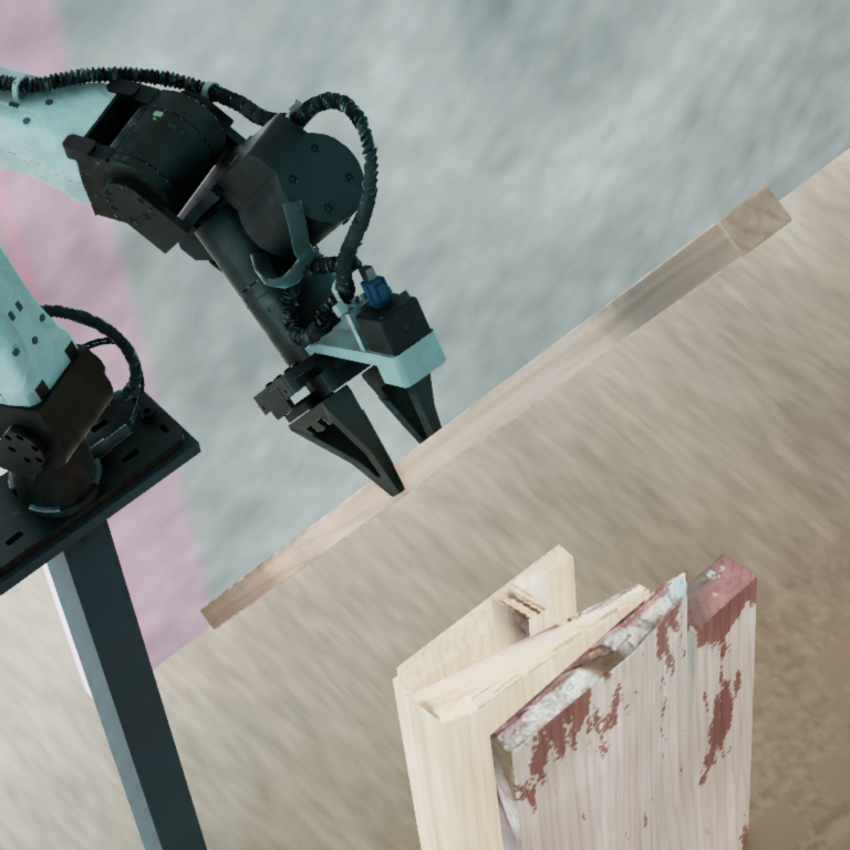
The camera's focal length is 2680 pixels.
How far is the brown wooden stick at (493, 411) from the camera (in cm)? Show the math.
Actual span ~ 2.0 cm
Opposite edges: (482, 396), (504, 425)
Span in the image = sqrt((504 - 482)**2 + (425 - 396)**2) = 36 px
Depth = focal length * actual span / span in the image = 2680 * 2.0 / 36 = 148.9 cm
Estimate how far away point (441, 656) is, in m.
2.30
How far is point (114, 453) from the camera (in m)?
2.05
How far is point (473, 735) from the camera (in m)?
2.26
